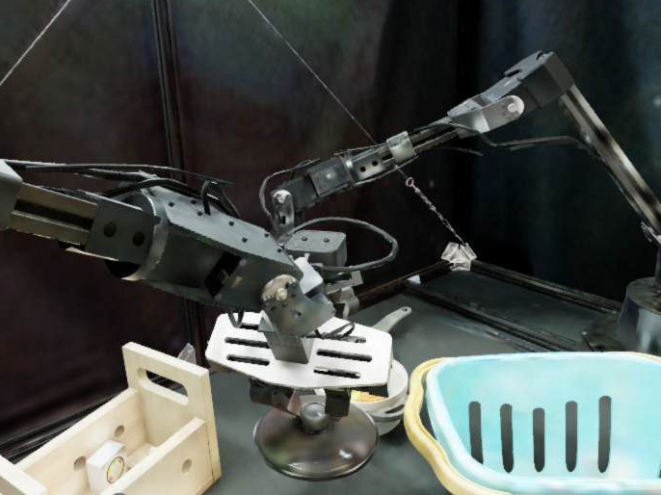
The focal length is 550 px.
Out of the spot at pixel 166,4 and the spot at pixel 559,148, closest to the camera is the spot at pixel 166,4.
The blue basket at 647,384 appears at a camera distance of 59.6 cm.
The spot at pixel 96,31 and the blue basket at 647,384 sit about 70.0 cm from each other.
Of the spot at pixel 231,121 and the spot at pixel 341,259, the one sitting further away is the spot at pixel 231,121.
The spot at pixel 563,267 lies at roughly 106.9 cm from the camera.
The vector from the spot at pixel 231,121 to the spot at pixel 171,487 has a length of 46.4 cm.
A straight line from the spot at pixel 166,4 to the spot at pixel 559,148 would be 68.1 cm long.
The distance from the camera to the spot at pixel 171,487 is 55.2 cm.
